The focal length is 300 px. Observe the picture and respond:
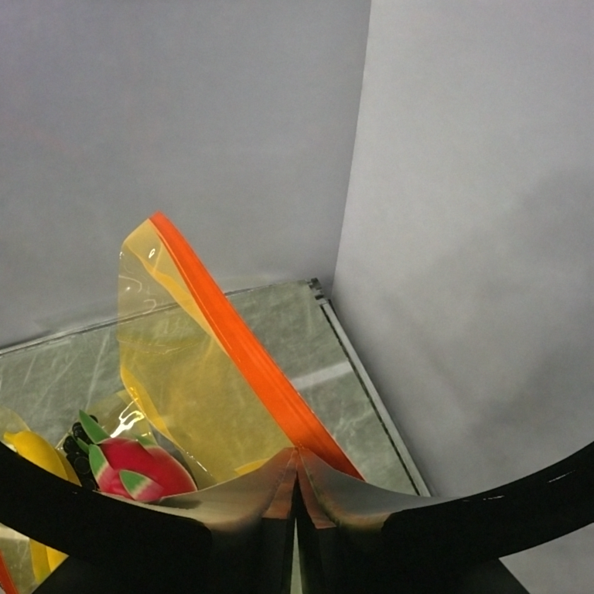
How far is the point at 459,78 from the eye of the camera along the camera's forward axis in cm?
14.8

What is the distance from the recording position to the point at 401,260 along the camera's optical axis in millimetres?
282

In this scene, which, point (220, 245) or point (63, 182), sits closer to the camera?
point (63, 182)

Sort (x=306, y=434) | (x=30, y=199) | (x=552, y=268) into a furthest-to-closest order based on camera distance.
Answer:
(x=30, y=199), (x=552, y=268), (x=306, y=434)

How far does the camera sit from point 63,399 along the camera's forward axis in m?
0.312

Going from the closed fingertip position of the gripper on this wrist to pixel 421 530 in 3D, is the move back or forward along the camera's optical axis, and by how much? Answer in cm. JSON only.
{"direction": "back", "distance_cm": 6.7}

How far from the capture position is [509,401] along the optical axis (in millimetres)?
172

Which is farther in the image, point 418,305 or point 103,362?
point 103,362

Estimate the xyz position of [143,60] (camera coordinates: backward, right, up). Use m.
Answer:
(-0.190, -0.144, 0.221)

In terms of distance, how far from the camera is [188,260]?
165 mm

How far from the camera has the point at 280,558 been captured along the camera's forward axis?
0.022 metres

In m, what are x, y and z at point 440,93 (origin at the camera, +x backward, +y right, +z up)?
(-0.171, 0.109, 0.154)

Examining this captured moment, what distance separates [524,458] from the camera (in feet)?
0.511

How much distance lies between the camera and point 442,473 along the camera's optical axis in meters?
0.258

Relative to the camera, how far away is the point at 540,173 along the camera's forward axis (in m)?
0.120

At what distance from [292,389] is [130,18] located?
0.325 meters

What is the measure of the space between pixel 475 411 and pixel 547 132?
21.5 cm

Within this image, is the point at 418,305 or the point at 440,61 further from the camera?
the point at 418,305

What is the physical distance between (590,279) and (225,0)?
1.144 ft

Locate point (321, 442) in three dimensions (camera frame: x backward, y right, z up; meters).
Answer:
(-0.095, 0.009, -0.051)

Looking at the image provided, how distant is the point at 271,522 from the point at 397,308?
11.80 inches

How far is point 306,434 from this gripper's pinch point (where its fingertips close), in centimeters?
0.8

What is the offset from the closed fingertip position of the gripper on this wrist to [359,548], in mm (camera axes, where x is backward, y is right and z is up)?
(77, 5, 31)

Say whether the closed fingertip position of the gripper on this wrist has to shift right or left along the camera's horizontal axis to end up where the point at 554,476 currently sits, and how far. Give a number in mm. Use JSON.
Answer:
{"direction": "right", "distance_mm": 22}

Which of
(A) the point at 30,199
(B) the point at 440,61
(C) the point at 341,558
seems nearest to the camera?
(C) the point at 341,558

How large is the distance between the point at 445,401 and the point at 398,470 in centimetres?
10.5

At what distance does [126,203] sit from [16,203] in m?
0.150
